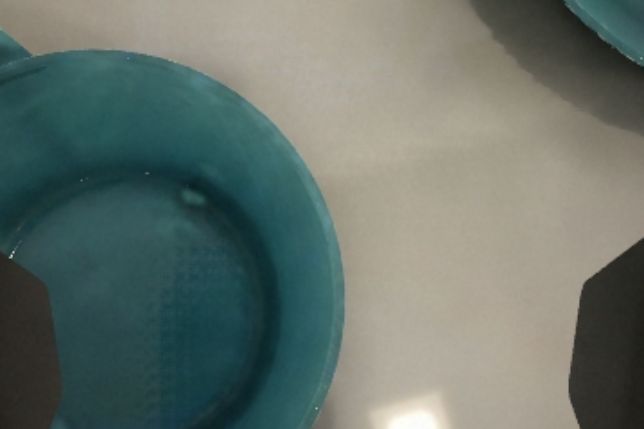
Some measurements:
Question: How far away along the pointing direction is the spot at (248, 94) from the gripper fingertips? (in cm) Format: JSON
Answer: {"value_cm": 17.0}

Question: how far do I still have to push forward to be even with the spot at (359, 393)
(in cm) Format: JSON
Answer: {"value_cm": 12.5}

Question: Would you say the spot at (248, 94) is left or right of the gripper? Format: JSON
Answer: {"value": "left"}

